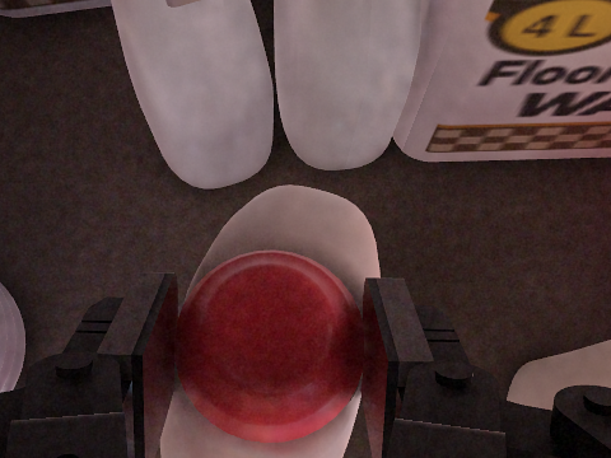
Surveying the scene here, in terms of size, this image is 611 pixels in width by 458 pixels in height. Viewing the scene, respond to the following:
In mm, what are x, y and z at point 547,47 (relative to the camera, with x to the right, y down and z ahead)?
(84, -63, 309)

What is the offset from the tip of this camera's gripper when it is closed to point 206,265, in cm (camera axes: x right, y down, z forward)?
(-1.2, -1.3, 0.8)

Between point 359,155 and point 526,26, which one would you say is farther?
point 359,155

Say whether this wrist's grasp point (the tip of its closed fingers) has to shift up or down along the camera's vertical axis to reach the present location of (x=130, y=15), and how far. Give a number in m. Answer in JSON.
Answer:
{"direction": "up", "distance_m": 0.090}

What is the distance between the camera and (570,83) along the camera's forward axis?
340 millimetres

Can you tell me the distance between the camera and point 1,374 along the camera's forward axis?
0.388 m

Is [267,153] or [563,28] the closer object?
[563,28]

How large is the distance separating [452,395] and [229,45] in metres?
0.210

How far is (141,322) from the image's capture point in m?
0.136

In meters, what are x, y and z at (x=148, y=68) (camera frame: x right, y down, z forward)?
(-0.055, -0.056, 0.311)

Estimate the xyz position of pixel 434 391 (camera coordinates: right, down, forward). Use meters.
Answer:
(0.017, 0.021, 0.116)

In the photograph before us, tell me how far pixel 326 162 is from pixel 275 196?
0.741 feet

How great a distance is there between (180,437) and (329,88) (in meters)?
0.190

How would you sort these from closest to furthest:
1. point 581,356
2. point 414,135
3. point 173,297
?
point 173,297 < point 581,356 < point 414,135

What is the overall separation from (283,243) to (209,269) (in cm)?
1.5

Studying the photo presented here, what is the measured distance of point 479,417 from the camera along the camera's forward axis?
0.110m

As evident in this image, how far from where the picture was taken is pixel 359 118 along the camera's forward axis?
1.172ft

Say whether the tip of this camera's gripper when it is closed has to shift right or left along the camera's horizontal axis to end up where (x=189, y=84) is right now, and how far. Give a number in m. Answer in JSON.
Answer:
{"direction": "left", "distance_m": 0.034}

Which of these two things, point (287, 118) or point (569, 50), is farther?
point (287, 118)

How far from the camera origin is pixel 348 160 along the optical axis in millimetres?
418

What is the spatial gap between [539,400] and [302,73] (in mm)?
161

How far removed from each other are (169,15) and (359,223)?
0.400ft

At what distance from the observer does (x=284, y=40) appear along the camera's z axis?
353 millimetres

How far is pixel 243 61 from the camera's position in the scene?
0.313 metres

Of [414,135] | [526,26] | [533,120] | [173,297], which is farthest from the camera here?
[414,135]

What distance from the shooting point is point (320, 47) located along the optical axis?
313 mm

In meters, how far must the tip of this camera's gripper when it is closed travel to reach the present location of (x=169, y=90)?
0.174
